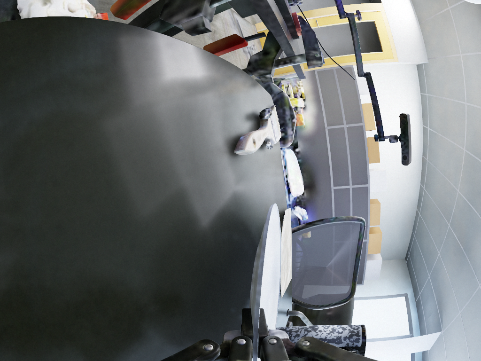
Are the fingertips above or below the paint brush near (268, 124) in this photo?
The fingertips appear below the paint brush near (268, 124) in the photo.

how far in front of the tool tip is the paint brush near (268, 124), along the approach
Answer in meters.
0.145 meters from the fingertips.

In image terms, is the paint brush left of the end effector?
No.

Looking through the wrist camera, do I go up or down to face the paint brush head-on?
It's up.

